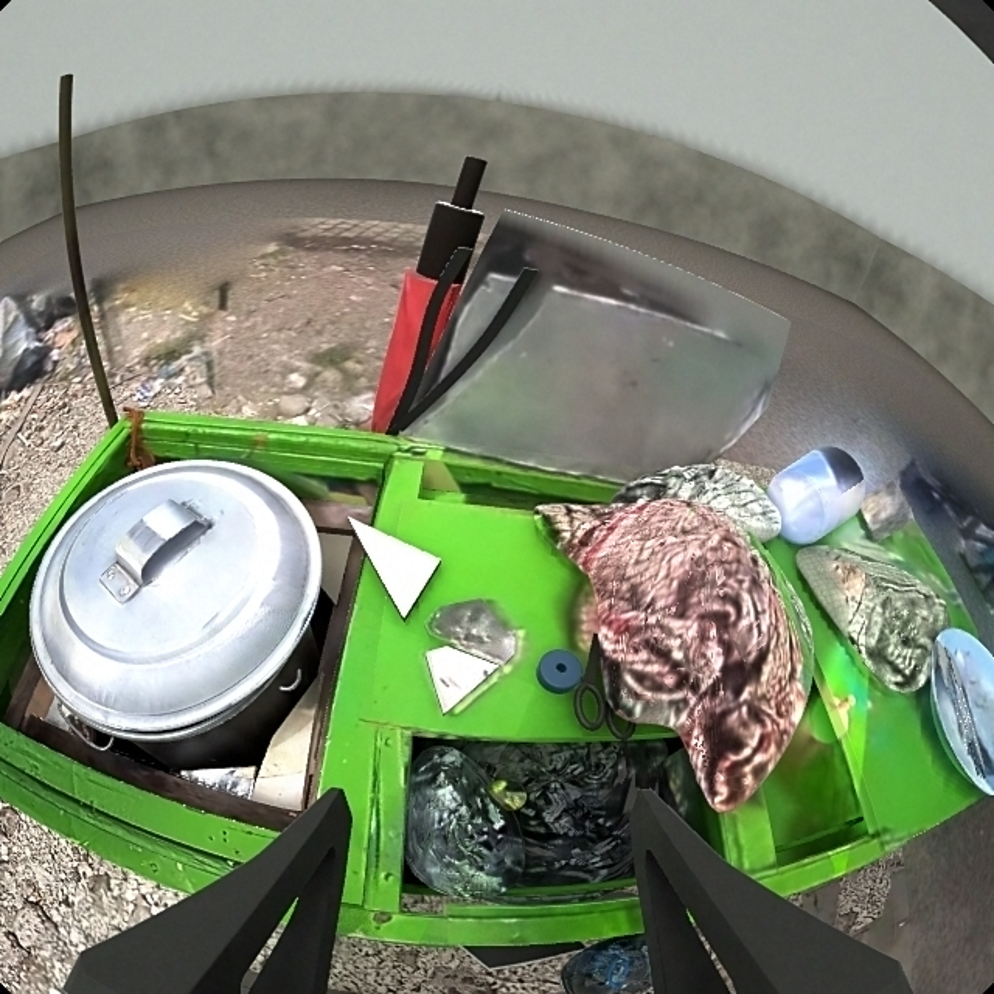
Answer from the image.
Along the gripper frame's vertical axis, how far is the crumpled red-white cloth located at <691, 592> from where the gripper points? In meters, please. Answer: 0.053 meters down
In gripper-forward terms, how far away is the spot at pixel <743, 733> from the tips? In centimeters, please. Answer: 13.5 centimeters
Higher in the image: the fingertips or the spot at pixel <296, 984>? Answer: the fingertips
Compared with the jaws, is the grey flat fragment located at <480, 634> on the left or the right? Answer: left
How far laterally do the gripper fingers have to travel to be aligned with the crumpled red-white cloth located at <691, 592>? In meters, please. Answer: 0.137 meters right
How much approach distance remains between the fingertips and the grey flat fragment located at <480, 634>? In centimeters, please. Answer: 22.0 centimeters
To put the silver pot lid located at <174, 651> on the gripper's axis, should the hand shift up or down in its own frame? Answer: down
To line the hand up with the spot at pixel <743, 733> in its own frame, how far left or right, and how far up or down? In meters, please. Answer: 0.167 meters right, then 0.128 meters down
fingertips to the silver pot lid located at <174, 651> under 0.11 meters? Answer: no
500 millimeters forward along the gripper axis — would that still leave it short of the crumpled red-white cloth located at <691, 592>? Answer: no
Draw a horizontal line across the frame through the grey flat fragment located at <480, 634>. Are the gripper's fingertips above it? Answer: no
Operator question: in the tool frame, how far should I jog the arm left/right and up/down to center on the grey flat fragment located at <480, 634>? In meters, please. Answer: 0.010 meters left, then 0.091 meters down
